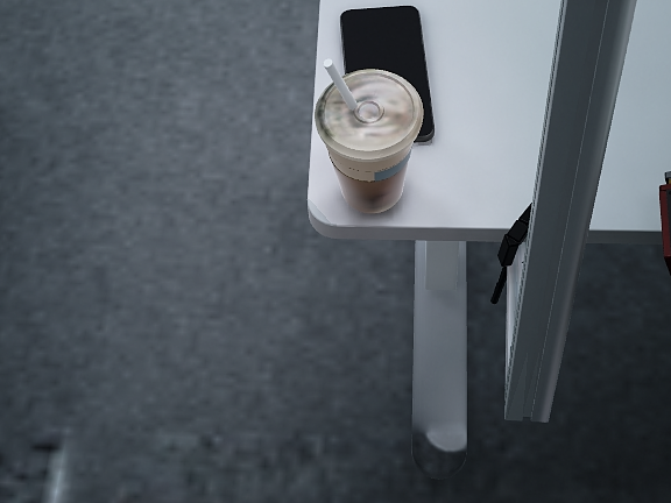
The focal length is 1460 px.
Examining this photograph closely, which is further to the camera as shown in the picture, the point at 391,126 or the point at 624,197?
the point at 624,197

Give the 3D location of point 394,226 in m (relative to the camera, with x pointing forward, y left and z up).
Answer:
(1.390, -0.056, 0.024)

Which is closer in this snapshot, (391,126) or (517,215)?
(391,126)

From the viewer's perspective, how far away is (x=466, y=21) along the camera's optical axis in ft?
4.98

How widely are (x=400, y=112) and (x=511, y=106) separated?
196 millimetres

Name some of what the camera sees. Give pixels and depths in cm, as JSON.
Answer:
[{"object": "drinking straw", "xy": [332, 68], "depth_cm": 124.4}]

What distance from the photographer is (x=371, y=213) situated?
4.588 ft

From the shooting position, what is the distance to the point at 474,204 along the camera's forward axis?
1400 millimetres

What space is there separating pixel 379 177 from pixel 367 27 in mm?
245

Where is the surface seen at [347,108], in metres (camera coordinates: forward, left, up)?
(1.308, -0.011, 0.128)

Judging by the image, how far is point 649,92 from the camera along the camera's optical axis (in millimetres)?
1461

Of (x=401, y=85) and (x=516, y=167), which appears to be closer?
(x=401, y=85)

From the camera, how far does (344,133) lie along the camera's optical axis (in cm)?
129.4

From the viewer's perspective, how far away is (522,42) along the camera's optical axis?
59.06 inches

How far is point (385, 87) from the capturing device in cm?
131.9

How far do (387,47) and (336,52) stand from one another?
0.05 m

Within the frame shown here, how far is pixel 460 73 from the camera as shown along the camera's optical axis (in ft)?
4.86
